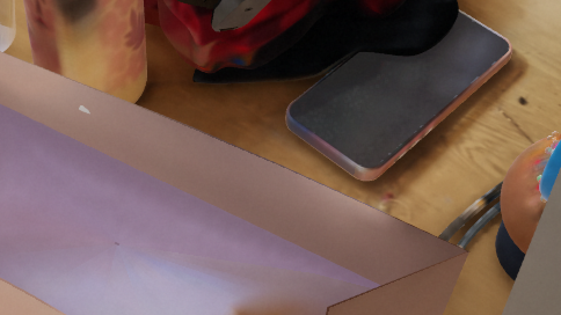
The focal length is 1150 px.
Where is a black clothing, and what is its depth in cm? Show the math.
Pixel: (432, 17)
Opposite edges: (192, 79), (457, 13)
Span in pixels = √((457 − 192)² + (79 − 13)²) = 273 px
Real span ≈ 19.6 cm
Depth = focal length × real span / span in pixels = 1150 × 19.6 / 273 = 82.6 cm
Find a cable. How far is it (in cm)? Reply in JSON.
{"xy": [488, 198], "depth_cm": 74.0}
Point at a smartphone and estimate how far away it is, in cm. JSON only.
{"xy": [356, 133], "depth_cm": 76.7}
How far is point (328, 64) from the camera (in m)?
0.811
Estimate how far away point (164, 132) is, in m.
0.464
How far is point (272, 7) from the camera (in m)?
0.763
